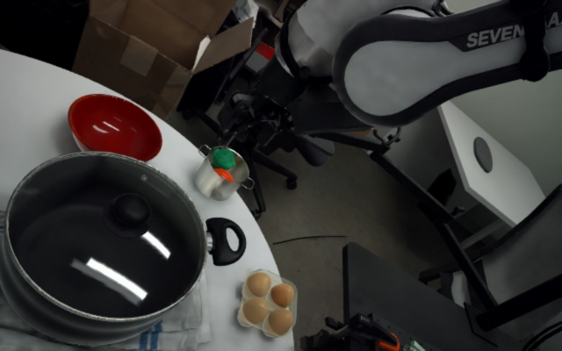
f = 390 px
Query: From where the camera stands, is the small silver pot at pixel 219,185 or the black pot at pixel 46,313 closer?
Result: the black pot
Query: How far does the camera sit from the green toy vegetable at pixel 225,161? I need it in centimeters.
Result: 77.3cm
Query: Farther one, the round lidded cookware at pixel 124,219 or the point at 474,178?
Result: the point at 474,178
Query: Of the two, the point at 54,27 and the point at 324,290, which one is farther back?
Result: the point at 324,290
